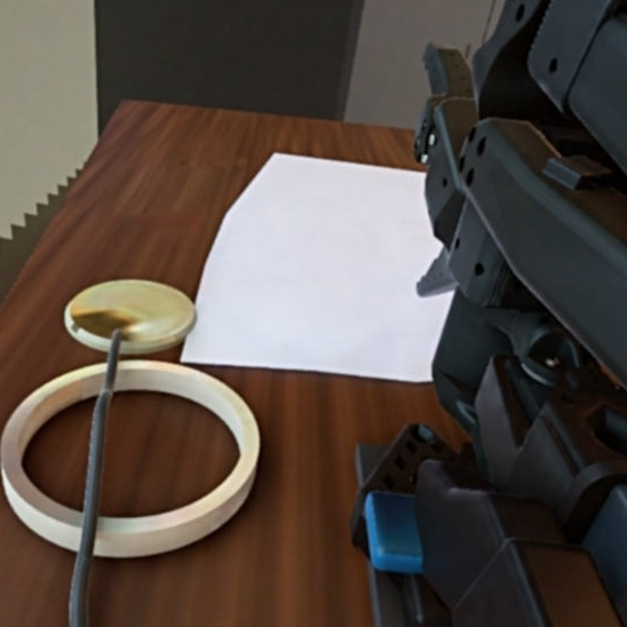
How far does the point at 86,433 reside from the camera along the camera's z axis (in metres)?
0.230

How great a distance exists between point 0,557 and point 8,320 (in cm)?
14.1

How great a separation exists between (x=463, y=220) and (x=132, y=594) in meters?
0.162

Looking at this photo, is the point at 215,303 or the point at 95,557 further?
the point at 215,303

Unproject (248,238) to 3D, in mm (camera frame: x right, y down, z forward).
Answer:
(-44, -51, 413)

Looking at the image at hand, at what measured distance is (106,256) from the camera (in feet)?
1.187

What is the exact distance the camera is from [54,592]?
171 mm

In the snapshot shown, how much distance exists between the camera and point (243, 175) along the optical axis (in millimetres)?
537

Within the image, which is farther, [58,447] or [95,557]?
[58,447]

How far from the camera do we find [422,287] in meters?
0.312

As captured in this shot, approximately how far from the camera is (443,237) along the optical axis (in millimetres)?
259

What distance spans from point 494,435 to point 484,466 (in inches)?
1.18

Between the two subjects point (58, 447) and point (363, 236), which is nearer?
point (58, 447)

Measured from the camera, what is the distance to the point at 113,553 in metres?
0.184

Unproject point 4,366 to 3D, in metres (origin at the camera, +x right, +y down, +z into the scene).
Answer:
(-0.135, 0.023, 0.256)

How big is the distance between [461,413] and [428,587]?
76 millimetres

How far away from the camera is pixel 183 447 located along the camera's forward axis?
0.232 meters
